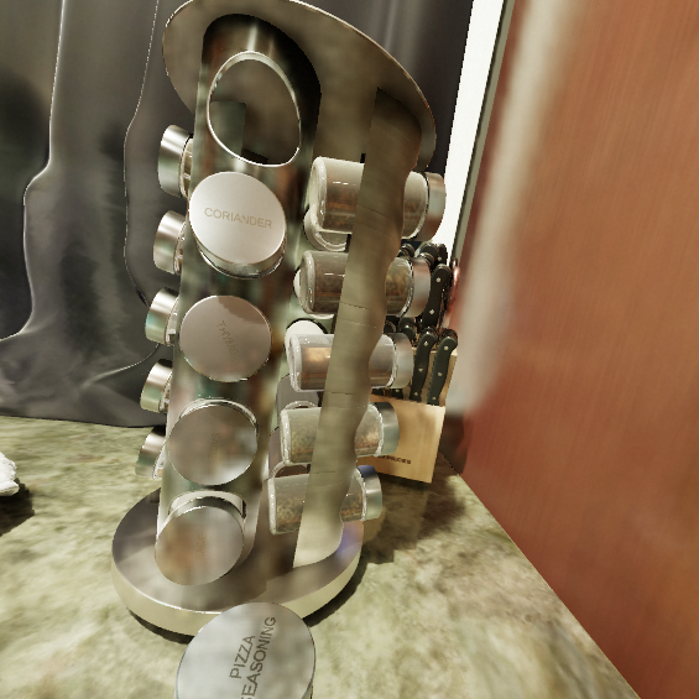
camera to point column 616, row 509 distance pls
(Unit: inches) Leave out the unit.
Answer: 8.2
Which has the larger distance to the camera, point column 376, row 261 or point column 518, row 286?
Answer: point column 518, row 286
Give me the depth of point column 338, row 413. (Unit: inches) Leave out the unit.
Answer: 8.0
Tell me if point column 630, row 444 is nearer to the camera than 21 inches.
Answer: Yes.
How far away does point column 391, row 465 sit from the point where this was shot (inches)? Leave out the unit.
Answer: 16.3
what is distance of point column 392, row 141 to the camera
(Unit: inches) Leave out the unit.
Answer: 7.8
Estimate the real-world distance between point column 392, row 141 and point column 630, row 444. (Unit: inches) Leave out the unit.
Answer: 10.3
